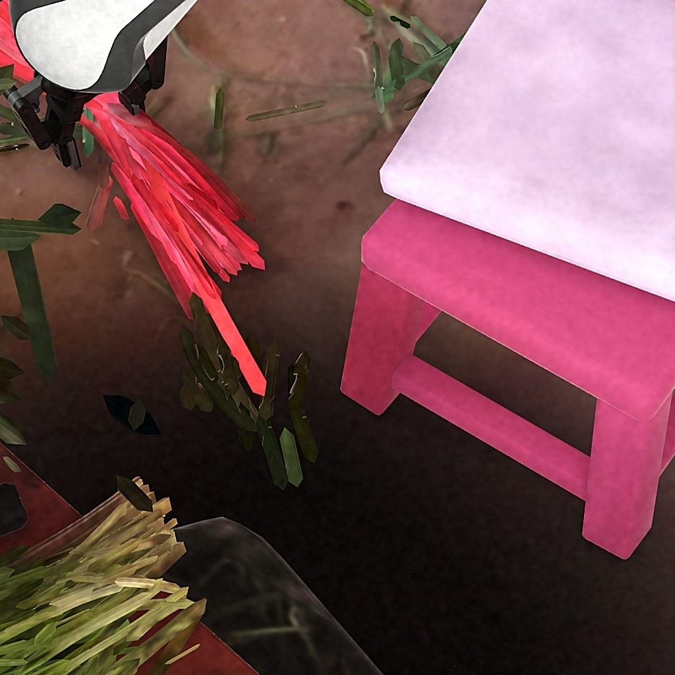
Can you tell how far point 571,304 is from the camera? A rough figure will do.
Answer:
around 4 ft
Depth-wise, which is further back, point 453,300 or point 68,534?
Answer:
point 453,300
please estimate depth for point 368,258
A rough figure will do.
Answer:
around 4 ft
how far apart point 68,534 and point 453,300
A rough figure will do.
Answer:
around 1 ft
Checking: how far is point 451,260 from my camera right now? A rough figure will do.
Answer:
around 4 ft
Depth estimate for point 490,188, please. A rough figure will do.
Answer:
around 4 ft
